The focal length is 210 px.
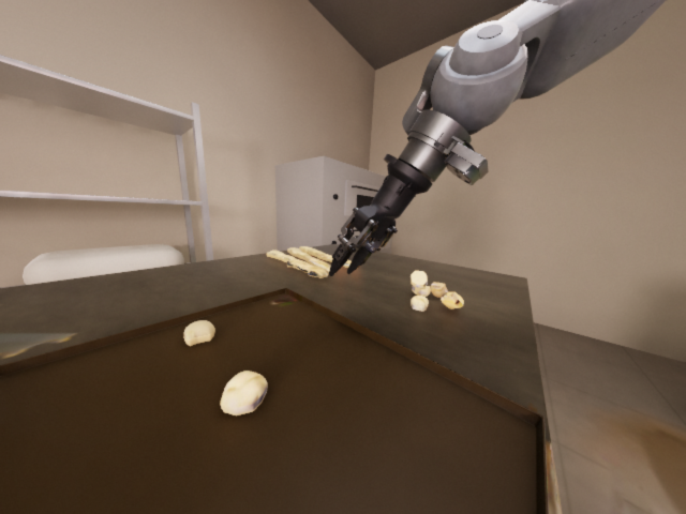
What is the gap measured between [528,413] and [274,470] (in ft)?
0.803

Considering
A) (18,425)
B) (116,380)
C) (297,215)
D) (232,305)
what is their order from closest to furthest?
1. (18,425)
2. (116,380)
3. (232,305)
4. (297,215)

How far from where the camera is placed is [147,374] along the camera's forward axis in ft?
0.799

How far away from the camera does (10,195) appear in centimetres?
84.0

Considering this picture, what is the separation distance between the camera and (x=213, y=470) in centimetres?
15.8

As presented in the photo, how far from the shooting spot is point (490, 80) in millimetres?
211

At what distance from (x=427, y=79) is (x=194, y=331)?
18.32 inches

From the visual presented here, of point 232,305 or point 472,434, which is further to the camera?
point 232,305

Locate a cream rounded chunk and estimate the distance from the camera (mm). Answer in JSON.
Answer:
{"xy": [191, 336], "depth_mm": 293}

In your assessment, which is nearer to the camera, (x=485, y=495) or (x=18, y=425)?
(x=485, y=495)

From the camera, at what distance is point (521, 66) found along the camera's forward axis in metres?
0.209

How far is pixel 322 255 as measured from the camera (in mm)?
863

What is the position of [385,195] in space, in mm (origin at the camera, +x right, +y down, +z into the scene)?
(59, -87, 288)

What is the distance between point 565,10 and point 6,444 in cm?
63.4

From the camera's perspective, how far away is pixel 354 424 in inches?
7.73

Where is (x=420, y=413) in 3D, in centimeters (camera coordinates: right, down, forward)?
(7.9, 16.1, 21.0)

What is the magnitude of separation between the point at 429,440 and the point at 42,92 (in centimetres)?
198.3

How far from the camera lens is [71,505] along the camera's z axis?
0.136 metres
